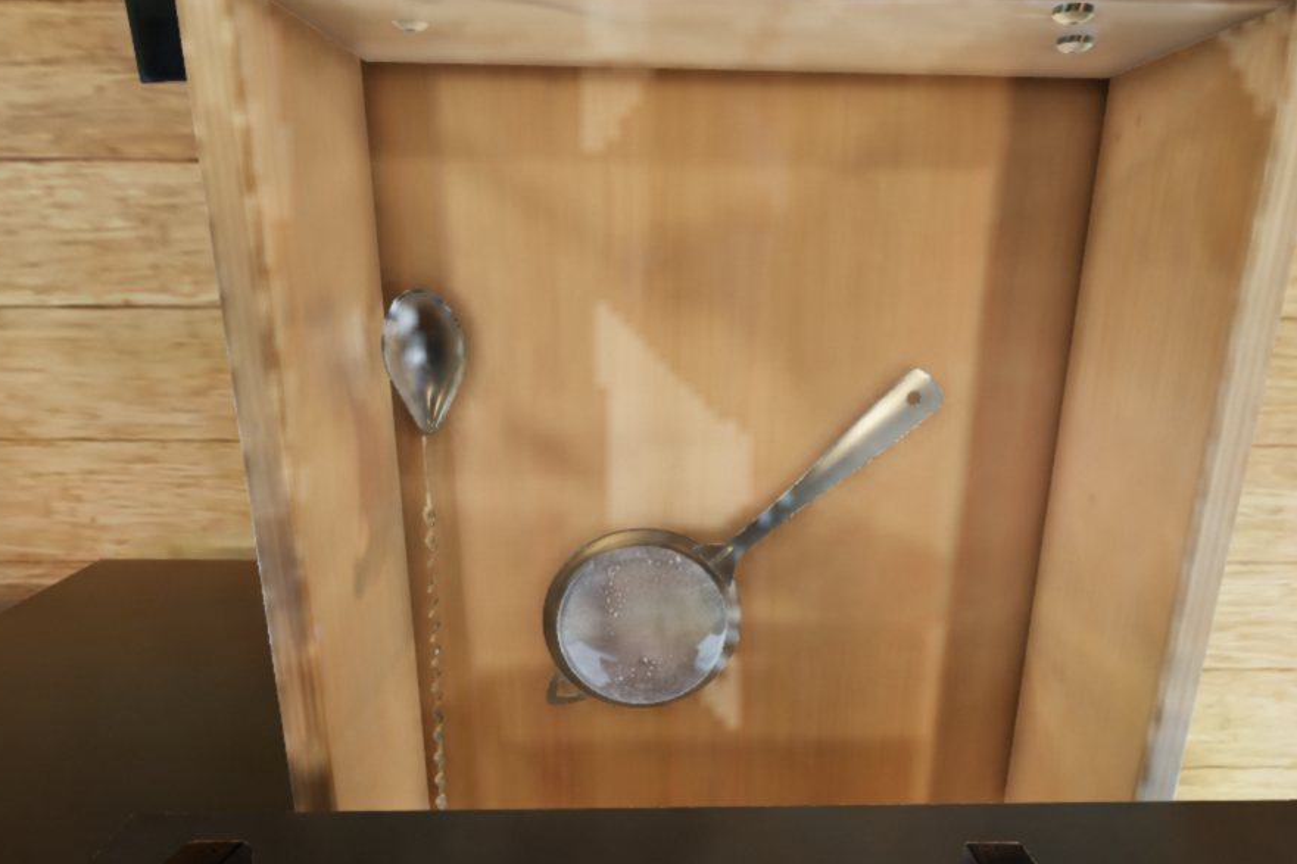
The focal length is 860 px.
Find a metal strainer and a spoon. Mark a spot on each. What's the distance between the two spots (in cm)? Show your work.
Metal strainer: pixel (607, 611), depth ≈ 32.0 cm
Spoon: pixel (414, 321), depth ≈ 28.8 cm
Offset in the image plane ≈ 11.7 cm
Depth offset = 32.0 − 28.8 = 3.2 cm
Straight-line distance = √(offset in the image plane² + depth offset²) = √(11.7² + 3.2²) = 12.1 cm
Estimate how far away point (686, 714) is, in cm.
35.1
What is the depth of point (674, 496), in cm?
32.3
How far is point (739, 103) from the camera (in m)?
0.282
